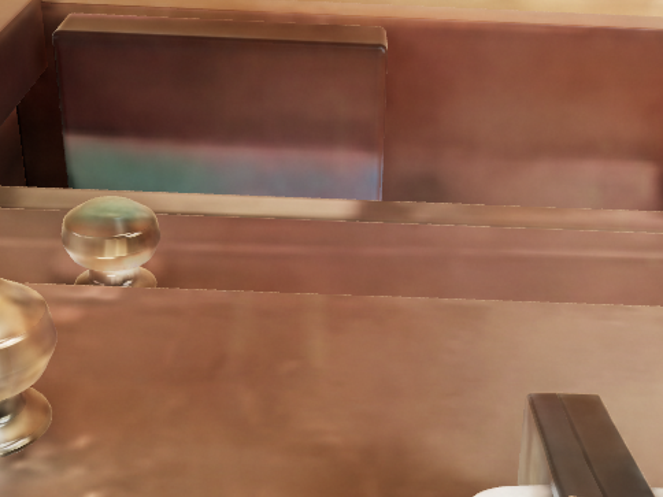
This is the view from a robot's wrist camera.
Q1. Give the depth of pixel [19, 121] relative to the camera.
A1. 62.3 cm.

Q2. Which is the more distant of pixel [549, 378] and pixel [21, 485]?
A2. Pixel [549, 378].

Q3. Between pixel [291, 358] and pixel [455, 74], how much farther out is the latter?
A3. 39.3 cm.

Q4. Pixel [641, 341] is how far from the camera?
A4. 22.3 cm.

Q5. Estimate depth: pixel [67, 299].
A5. 23.2 cm.

